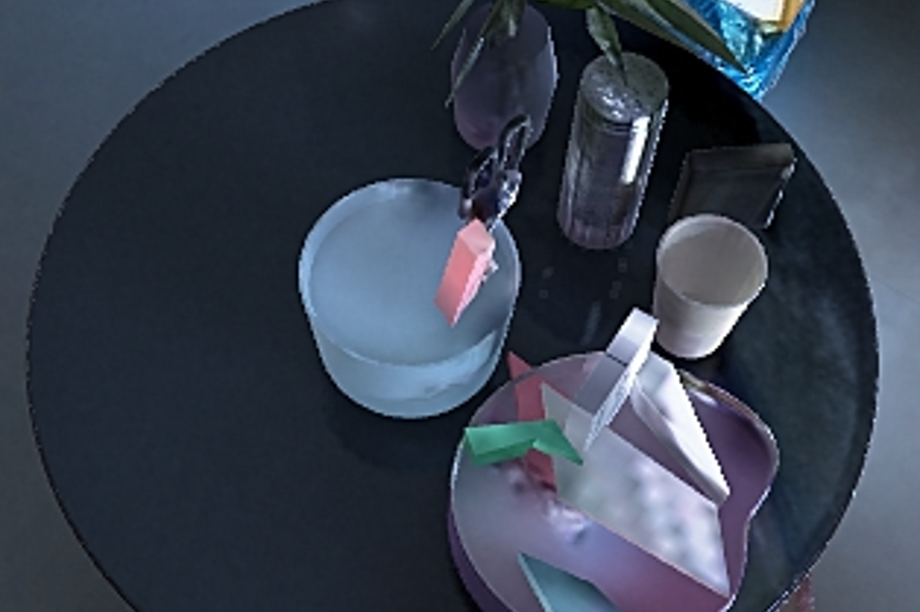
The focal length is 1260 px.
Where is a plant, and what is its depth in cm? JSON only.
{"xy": [508, 30], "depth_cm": 105.7}
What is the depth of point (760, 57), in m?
1.617
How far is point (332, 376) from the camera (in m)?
1.040
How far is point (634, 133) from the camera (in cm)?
97.0
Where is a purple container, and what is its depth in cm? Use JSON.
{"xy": [578, 458], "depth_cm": 94.3}
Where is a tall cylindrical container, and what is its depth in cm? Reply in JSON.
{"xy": [625, 121], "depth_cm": 95.8}
